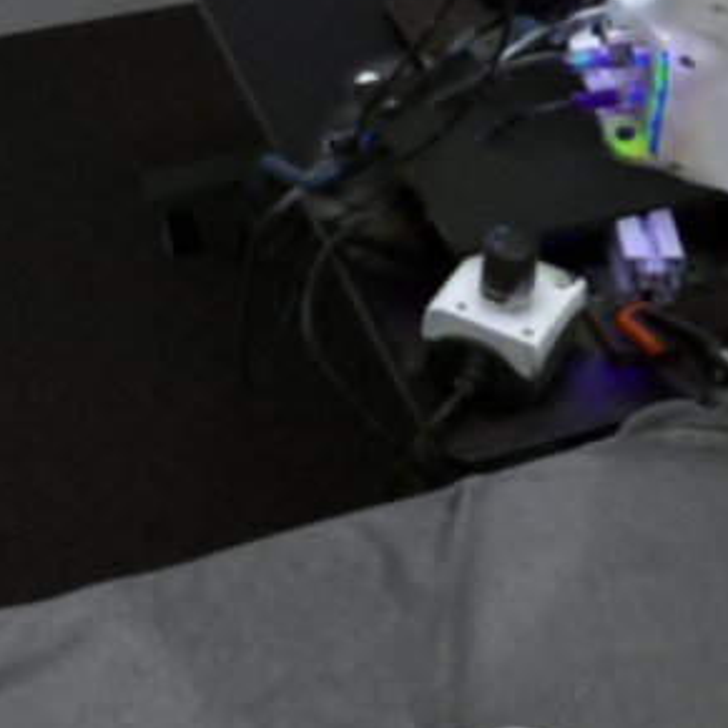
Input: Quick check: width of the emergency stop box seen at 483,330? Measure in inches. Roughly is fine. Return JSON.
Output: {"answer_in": 4}
